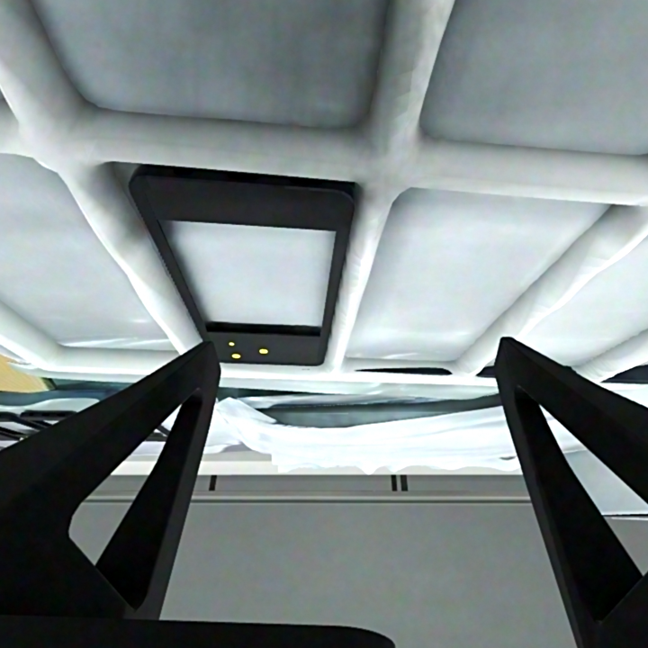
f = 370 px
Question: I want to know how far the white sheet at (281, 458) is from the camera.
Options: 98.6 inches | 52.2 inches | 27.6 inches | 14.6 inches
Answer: 27.6 inches

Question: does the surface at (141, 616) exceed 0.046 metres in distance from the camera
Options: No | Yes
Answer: Yes

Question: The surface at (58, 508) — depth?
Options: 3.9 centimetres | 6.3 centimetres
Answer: 6.3 centimetres

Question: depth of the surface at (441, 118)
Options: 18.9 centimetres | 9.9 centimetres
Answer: 9.9 centimetres

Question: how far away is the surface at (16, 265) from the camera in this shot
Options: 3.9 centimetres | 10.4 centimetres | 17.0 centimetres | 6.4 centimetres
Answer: 17.0 centimetres

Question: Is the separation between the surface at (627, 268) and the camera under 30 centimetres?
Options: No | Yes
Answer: Yes

